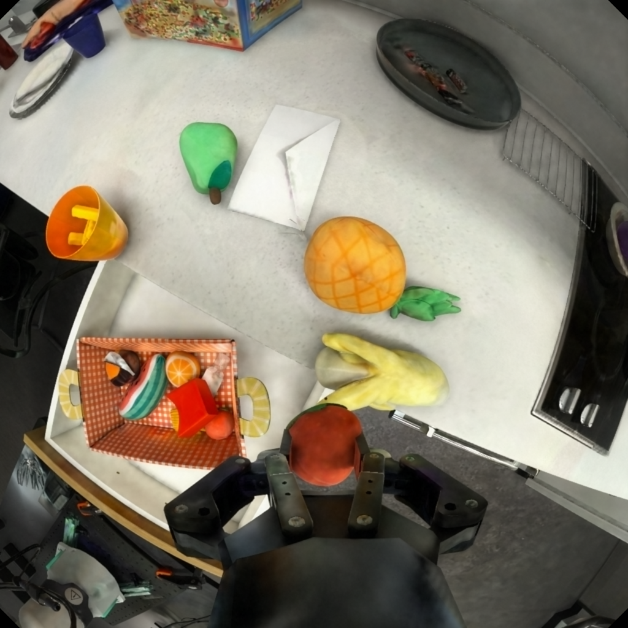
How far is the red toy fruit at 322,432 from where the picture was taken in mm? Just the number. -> 170
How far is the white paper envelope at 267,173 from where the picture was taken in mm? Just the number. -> 311
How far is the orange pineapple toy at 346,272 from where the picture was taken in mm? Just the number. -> 232
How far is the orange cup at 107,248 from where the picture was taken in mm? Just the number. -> 257
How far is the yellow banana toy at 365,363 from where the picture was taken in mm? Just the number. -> 264
